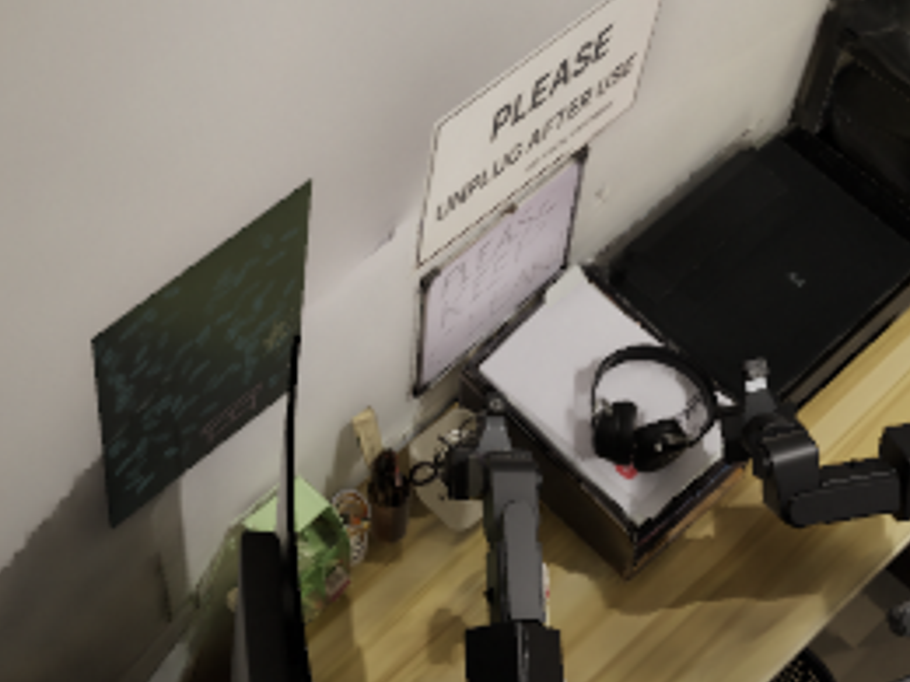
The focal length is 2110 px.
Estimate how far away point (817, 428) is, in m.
3.09
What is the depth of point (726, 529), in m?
3.00
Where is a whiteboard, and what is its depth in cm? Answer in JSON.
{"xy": [463, 288], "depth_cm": 281.3}
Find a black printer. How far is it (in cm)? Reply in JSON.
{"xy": [820, 243], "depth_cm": 307.9}
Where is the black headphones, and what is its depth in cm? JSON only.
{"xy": [652, 445], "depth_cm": 281.3}
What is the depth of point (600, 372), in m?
2.88
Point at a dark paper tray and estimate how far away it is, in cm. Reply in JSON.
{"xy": [596, 505], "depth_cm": 284.4}
